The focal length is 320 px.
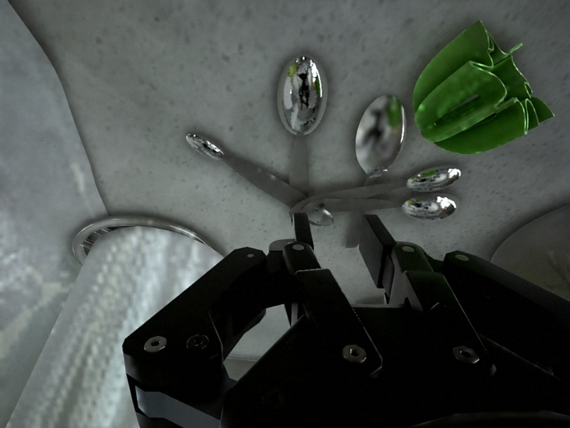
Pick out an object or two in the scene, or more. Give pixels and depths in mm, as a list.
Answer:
- metal spoon (381,117): 195 mm

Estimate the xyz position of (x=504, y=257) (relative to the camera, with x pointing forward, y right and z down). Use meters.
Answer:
(0.297, 0.204, 0.040)

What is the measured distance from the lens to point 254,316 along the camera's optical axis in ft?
0.395

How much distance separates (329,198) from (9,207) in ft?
0.816

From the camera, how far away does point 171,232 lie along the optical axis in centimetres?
27.8

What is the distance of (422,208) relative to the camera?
25.2 cm

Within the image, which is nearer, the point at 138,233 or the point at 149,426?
the point at 149,426

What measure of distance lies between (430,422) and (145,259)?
25.0 cm

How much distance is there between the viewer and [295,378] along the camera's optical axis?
0.072 m

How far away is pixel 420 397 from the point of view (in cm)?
6.9

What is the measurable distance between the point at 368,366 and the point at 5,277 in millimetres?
335

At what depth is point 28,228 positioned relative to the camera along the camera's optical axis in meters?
0.272

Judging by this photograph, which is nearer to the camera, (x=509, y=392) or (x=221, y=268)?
(x=509, y=392)

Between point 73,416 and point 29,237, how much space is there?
16.9cm

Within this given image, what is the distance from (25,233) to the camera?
0.274m

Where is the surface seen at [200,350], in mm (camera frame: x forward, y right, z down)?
(75, -20, 32)

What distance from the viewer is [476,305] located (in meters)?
0.121

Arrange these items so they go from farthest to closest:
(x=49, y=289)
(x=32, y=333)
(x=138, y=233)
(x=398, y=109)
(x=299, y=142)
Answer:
(x=49, y=289), (x=32, y=333), (x=138, y=233), (x=299, y=142), (x=398, y=109)
